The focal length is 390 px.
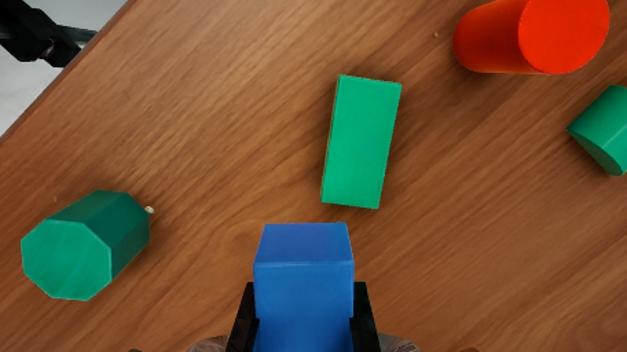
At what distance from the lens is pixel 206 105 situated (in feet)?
0.626

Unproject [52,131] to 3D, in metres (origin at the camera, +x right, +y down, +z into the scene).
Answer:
(-0.129, -0.022, 0.194)

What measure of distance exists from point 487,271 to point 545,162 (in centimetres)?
6.6

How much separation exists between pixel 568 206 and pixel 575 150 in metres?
0.031

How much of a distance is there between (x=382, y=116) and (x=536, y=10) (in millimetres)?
72

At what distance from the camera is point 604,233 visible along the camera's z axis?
0.691ft

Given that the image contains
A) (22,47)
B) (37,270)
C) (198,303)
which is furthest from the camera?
(22,47)

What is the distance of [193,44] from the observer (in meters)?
0.183

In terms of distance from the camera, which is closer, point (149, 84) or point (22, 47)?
point (149, 84)

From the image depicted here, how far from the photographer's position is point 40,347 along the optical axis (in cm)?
22.8

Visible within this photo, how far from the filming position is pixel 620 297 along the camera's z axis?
222mm

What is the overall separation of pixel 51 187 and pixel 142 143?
0.054 metres

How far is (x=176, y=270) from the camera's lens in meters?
0.215

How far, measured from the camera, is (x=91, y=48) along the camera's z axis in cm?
18.4

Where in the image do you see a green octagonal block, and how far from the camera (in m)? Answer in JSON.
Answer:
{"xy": [84, 233], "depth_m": 0.164}

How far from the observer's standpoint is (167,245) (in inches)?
8.31

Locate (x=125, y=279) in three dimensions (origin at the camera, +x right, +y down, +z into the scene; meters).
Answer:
(-0.103, 0.057, 0.217)

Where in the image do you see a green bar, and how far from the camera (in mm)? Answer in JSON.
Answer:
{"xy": [365, 165], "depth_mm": 184}

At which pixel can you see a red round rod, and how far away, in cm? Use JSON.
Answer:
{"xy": [569, 25], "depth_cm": 12.4}

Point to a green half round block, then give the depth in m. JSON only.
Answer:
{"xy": [613, 117], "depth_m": 0.180}
